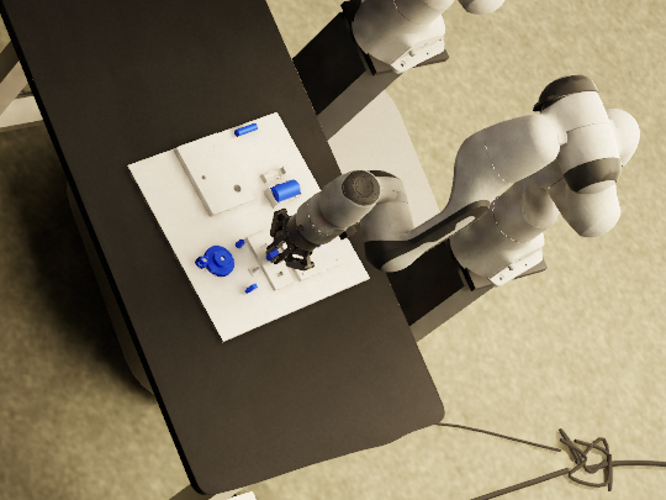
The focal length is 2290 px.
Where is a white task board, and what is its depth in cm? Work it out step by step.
Position in the image: (210, 174)
Edge pixels: (202, 138), (295, 310)
Span in pixels = √((295 − 202)² + (310 − 138)²) = 196 px
Physical span ≈ 38.2 cm
Depth = focal length × physical span ÷ span in pixels = 2290 × 38.2 ÷ 196 = 446.3 cm
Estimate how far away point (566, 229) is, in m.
5.98
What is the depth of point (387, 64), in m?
4.78
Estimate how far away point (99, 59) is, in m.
4.44
